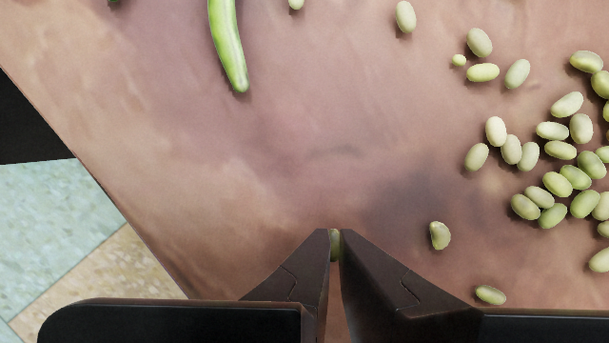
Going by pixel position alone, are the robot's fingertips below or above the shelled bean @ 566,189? Below
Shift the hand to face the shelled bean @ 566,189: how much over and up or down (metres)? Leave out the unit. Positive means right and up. +0.089, +0.013
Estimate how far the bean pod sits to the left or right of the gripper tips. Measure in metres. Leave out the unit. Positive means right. -0.038
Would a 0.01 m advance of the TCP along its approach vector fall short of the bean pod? Yes
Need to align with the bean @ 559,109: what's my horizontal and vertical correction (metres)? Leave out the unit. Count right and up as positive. +0.085, +0.042
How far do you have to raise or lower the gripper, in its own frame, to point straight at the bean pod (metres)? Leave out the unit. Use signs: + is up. +0.074
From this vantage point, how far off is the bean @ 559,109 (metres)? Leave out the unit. 0.120
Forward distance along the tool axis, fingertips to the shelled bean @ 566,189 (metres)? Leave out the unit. 0.019
